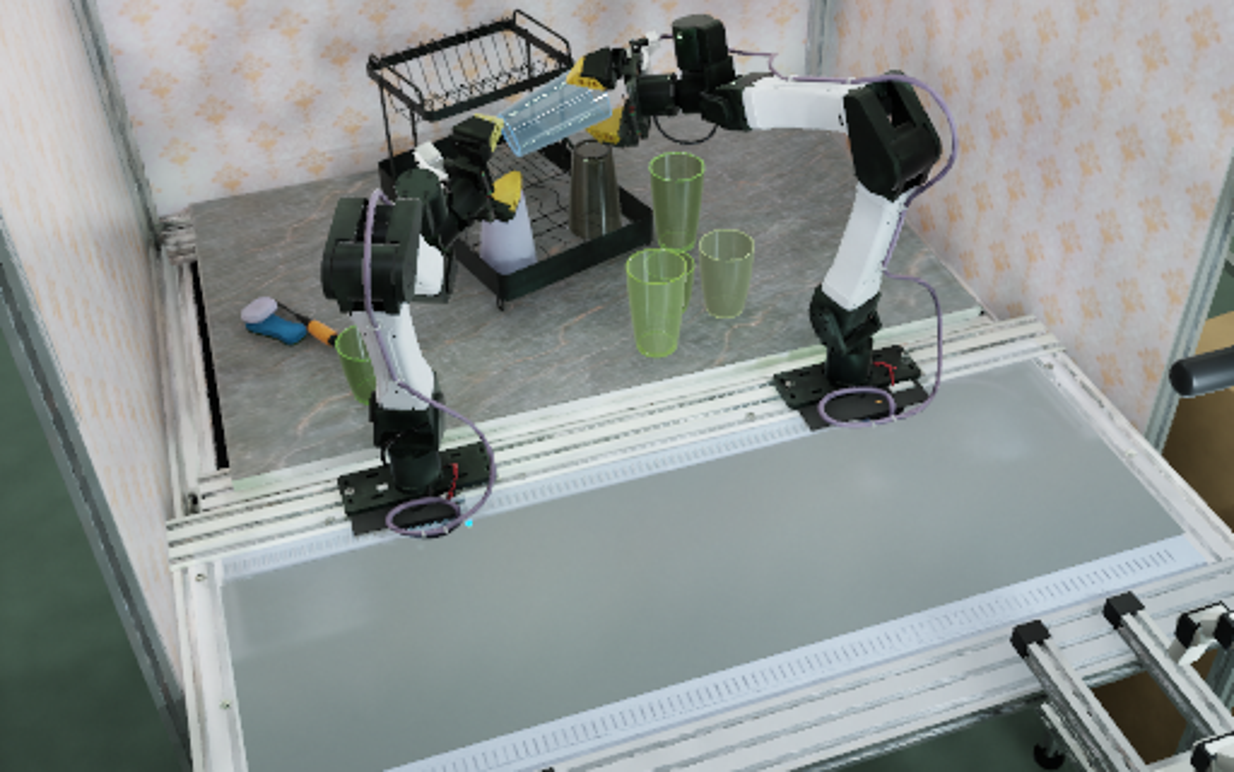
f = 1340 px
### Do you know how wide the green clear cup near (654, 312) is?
About 0.07 m

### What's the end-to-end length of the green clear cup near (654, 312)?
About 0.15 m

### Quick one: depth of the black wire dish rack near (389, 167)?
About 2.22 m

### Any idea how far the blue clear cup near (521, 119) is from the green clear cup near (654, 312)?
About 0.32 m

